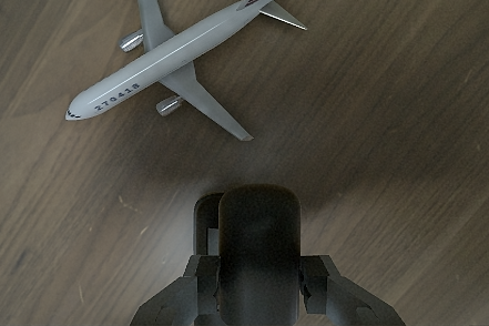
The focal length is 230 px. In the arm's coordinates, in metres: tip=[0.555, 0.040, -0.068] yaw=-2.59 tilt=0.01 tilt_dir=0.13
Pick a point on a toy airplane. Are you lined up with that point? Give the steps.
Toy airplane: pixel (165, 55)
Spot straight below the gripper: (257, 237)
Error right in the picture ≈ -0.049 m
Error up in the picture ≈ 0.109 m
Picture right, in the arm's axes = (cos(yaw), sin(yaw)) = (cos(-2.59), sin(-2.59)) = (-0.852, -0.524)
Picture up, in the arm's axes = (-sin(yaw), cos(yaw)) = (0.524, -0.852)
Move = error right × picture right + error up × picture up = -0.049 × (-0.852, -0.524) + 0.109 × (0.524, -0.852) = (0.099, -0.067) m
Target = tip + move = (0.555, 0.040) + (0.099, -0.067) = (0.654, -0.027) m
Length of the move = √(0.099² + (-0.067)²) = 0.120 m
Lined up (within 0.02 m)? 0.120 ≥ 0.02, so no
